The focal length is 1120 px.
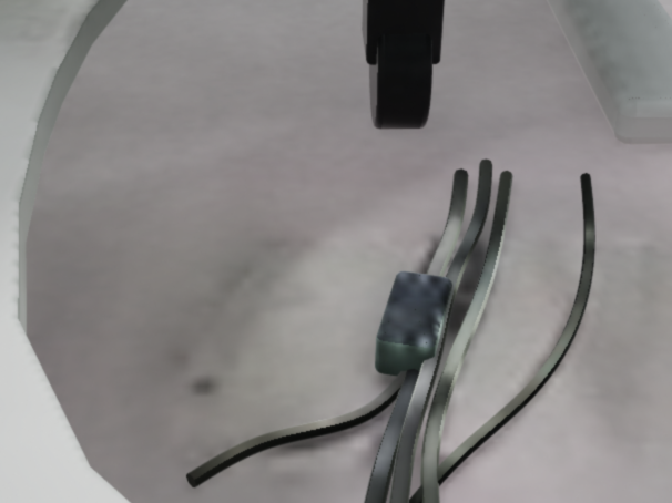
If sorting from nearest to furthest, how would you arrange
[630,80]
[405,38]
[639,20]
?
[405,38]
[630,80]
[639,20]

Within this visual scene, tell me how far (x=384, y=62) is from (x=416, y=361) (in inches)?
8.57

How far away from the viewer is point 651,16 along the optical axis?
776mm

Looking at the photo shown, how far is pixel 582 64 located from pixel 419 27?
0.532ft

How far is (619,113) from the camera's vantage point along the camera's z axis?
2.217 feet

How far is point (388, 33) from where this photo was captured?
0.648 meters

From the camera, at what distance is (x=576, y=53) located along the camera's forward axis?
2.541ft

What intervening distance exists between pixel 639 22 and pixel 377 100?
0.222 meters

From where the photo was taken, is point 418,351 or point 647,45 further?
point 647,45

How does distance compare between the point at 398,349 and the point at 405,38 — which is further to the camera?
the point at 405,38

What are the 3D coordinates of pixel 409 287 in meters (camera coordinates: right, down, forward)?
(0.035, 0.017, 0.526)

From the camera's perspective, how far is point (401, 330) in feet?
1.637

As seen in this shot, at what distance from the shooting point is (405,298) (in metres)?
0.519

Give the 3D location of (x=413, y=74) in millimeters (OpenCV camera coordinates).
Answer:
(45, -102, 649)

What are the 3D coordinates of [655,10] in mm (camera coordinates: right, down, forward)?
(224, -169, 785)

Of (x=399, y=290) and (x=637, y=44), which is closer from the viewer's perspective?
(x=399, y=290)

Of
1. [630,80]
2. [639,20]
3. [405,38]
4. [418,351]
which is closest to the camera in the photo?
[418,351]

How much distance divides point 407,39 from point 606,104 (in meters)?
0.142

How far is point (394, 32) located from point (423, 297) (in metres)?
0.196

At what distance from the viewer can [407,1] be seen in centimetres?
63.7

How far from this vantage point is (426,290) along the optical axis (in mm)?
524

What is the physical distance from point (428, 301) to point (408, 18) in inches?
7.94

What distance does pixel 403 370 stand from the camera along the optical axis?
19.76 inches
